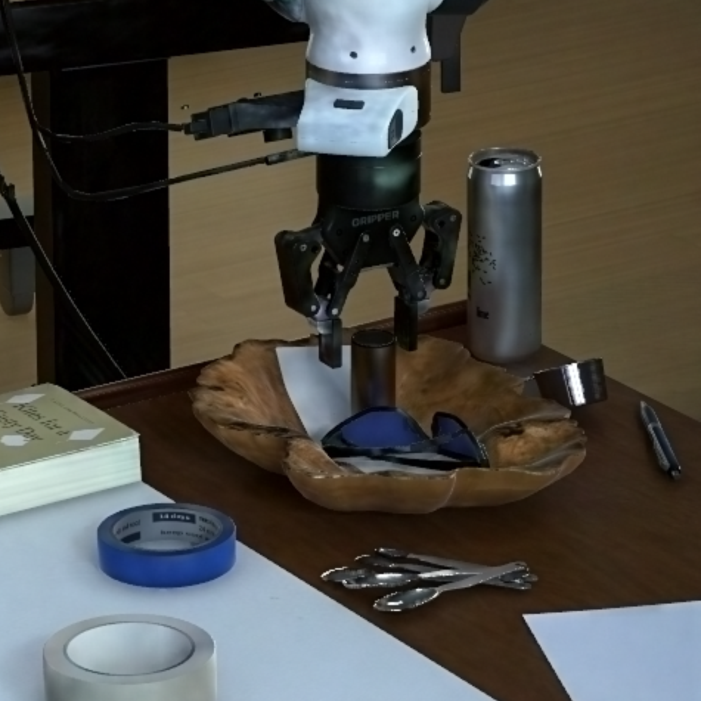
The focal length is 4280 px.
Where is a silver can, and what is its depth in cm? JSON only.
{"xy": [496, 247], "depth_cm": 322.3}
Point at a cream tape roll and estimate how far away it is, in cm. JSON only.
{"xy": [166, 697], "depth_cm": 264.4}
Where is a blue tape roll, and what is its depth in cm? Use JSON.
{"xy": [163, 518], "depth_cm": 294.7}
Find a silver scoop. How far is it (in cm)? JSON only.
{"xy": [570, 394], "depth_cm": 312.1}
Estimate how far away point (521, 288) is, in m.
3.235
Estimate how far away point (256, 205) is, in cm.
493.0
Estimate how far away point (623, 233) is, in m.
4.802
